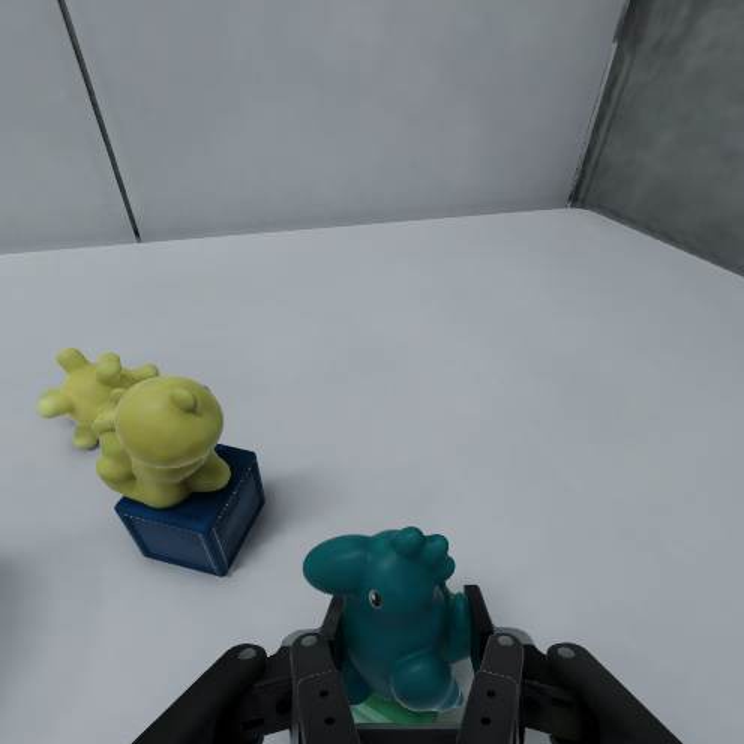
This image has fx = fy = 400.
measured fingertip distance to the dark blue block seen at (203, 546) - 12 centimeters
